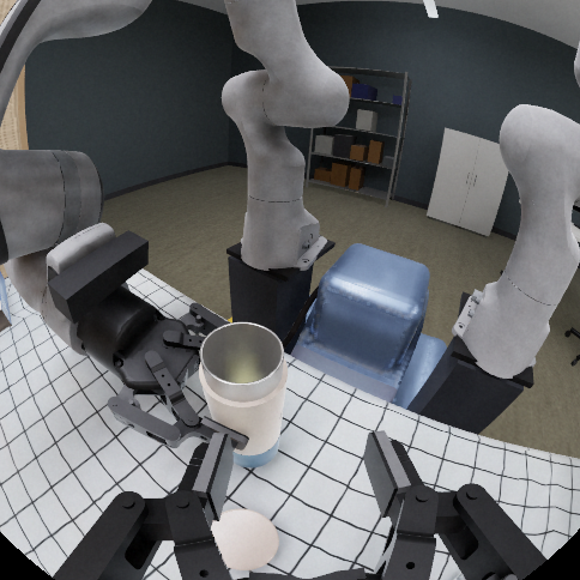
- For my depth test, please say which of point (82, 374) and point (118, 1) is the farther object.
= point (82, 374)
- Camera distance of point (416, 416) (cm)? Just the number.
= 30.3
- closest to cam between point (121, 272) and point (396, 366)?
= point (121, 272)
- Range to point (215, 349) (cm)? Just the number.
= 19.0
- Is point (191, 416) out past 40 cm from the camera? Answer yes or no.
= No
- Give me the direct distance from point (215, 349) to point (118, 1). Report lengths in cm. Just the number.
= 31.2
